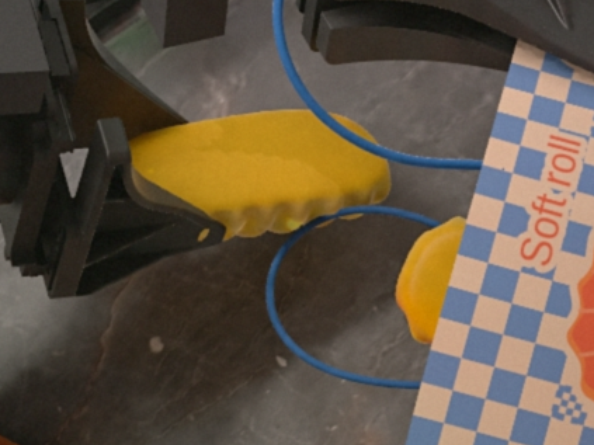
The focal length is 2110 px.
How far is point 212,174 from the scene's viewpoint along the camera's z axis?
3.102ft

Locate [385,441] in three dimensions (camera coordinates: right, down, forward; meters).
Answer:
(0.041, 0.101, 0.966)

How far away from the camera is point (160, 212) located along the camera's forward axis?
0.912m

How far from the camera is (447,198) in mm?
1037

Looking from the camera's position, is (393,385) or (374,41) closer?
(374,41)

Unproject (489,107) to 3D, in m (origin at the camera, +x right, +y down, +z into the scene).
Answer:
(0.097, -0.058, 1.067)

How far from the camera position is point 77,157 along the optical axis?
1.050 metres

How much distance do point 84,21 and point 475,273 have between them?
250 mm

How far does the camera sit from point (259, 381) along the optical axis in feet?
3.224

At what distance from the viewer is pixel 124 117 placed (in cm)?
95.3

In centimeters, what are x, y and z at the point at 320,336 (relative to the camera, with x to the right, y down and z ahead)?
(1.1, 5.4, 99.6)

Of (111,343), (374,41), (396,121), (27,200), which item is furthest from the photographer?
(396,121)

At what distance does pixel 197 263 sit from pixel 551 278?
0.324m

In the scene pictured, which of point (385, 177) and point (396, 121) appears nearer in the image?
point (385, 177)

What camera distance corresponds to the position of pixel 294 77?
720mm

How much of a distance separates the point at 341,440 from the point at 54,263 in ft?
0.536

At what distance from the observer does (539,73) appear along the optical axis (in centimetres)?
75.8

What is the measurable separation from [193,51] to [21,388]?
209 mm

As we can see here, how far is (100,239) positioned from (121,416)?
0.349ft

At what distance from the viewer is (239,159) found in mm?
958

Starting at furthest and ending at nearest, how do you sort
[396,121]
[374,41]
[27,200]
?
[396,121] > [27,200] > [374,41]

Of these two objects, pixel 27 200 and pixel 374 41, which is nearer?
pixel 374 41

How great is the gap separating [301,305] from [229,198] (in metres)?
0.089
